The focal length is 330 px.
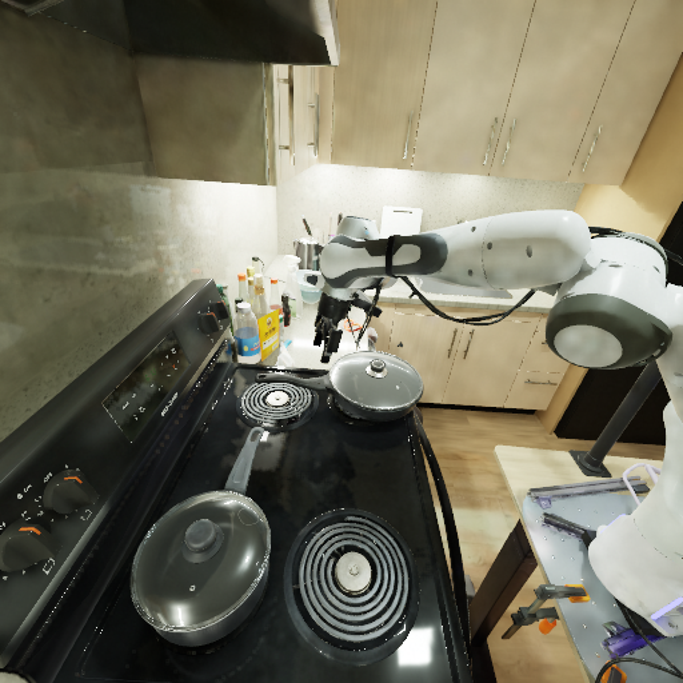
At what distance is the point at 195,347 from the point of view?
0.785m

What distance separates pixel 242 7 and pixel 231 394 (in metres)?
0.868

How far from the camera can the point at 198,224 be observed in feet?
3.401

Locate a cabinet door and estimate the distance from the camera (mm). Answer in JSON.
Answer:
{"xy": [602, 138], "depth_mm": 1627}

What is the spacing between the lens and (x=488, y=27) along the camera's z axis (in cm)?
143.1

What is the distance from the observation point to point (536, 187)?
202.1 cm

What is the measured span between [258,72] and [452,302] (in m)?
1.382

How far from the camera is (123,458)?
0.535m

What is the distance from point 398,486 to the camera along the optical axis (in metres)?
0.733

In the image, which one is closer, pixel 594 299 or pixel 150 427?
pixel 594 299

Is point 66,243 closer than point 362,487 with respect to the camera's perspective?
Yes

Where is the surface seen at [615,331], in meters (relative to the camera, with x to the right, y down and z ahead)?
(0.305, -0.011, 0.366)

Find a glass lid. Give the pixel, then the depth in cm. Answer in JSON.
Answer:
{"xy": [194, 538], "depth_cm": 46.5}

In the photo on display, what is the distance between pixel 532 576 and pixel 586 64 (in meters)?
2.290

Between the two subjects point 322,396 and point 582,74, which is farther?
point 582,74

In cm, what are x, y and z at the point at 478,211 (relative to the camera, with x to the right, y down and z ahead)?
(87.3, -83.0, 210.2)

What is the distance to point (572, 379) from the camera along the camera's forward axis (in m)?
1.989

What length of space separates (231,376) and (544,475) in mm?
936

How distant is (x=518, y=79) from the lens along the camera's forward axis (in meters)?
1.519
